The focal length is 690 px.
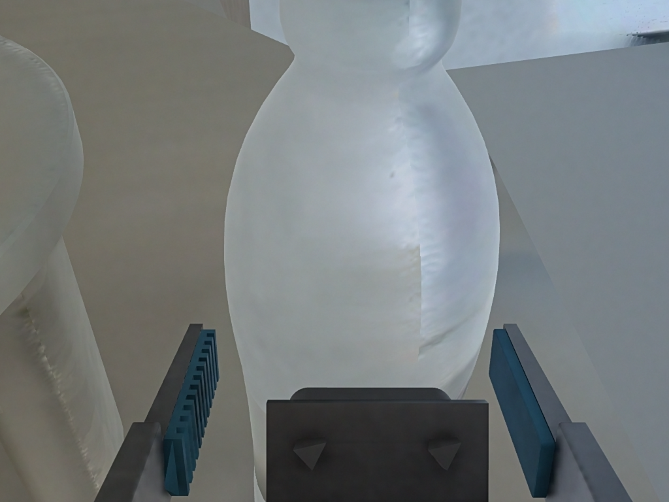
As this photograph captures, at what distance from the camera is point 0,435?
0.21 metres

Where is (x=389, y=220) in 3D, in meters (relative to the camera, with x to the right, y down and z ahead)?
(0.010, -0.005, 0.124)

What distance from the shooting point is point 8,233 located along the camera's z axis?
0.14 m

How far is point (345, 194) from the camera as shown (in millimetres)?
123

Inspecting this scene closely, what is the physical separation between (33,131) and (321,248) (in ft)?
0.29

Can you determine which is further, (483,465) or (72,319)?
(72,319)

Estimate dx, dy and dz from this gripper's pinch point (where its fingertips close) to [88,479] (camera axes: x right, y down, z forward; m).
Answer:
(-0.087, 0.047, 0.034)

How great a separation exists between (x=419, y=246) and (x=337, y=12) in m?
0.04

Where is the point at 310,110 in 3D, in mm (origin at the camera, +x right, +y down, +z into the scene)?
(-4, -25, 124)

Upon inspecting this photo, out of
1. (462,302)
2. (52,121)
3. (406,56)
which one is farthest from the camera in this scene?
(52,121)

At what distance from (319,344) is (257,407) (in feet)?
0.14

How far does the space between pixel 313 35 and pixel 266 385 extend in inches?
3.14

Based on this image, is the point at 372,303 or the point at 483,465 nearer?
the point at 483,465

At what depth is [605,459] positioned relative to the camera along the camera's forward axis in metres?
0.14

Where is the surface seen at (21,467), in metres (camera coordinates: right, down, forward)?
(-0.098, 0.068, 0.217)

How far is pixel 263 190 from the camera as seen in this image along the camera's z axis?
131mm

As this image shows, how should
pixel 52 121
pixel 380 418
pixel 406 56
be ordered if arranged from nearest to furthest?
pixel 380 418
pixel 406 56
pixel 52 121

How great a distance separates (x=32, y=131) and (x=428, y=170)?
0.10m

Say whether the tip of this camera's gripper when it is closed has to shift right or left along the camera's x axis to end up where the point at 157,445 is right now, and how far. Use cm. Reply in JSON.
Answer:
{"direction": "left", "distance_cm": 4.2}

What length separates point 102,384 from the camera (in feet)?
0.82

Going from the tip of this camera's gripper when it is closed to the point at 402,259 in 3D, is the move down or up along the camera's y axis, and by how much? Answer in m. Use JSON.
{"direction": "up", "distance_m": 0.027}

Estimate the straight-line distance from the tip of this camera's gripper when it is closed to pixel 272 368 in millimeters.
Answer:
49

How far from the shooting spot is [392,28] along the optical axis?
4.35 inches

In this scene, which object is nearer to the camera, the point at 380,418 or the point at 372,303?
the point at 380,418

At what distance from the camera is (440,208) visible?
127mm

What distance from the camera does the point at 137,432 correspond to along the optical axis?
0.466ft

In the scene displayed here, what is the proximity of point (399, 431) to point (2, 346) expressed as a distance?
13.7cm
